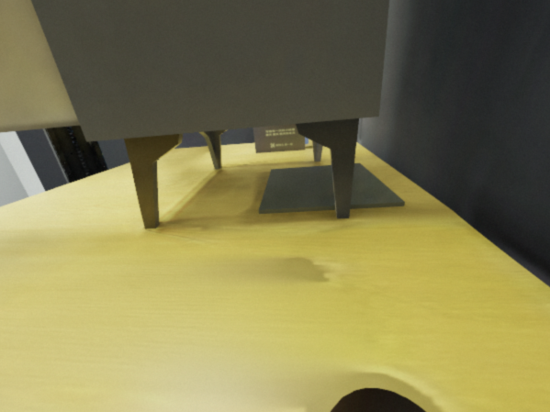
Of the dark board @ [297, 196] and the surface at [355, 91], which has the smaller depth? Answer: The surface at [355, 91]
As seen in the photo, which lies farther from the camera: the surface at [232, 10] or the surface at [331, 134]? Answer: The surface at [331, 134]
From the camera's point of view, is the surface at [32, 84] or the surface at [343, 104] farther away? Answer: The surface at [32, 84]
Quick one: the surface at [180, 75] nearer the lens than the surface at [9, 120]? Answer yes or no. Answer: Yes
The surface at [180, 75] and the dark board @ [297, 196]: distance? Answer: Roughly 21.9 cm
